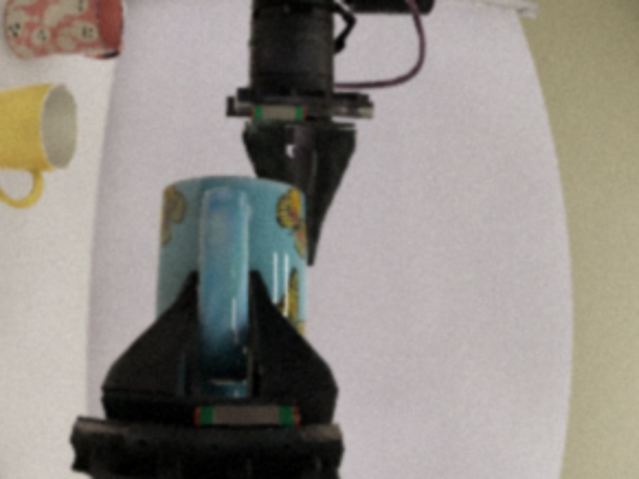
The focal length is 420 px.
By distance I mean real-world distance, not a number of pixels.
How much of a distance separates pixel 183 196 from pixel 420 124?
667mm

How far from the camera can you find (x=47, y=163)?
0.288 metres

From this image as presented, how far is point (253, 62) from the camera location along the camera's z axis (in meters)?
0.242

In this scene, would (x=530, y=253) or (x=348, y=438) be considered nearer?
(x=348, y=438)

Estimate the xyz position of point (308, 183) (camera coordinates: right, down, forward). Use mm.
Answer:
(-6, -31, 231)

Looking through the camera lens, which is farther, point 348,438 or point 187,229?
point 348,438

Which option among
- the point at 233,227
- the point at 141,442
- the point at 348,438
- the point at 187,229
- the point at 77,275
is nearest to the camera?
the point at 141,442

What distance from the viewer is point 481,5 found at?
839 millimetres

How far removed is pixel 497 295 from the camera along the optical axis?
757 mm

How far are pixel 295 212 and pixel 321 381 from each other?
0.111 m

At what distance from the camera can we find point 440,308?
73.5 cm

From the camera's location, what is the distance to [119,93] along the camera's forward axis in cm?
69.3

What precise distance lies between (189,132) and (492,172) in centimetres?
59.4

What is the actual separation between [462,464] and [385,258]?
43.5 centimetres

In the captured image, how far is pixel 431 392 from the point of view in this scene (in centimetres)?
71.2

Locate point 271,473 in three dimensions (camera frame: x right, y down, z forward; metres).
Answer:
(-0.011, 0.069, 0.110)

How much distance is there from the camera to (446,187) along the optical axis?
769 mm
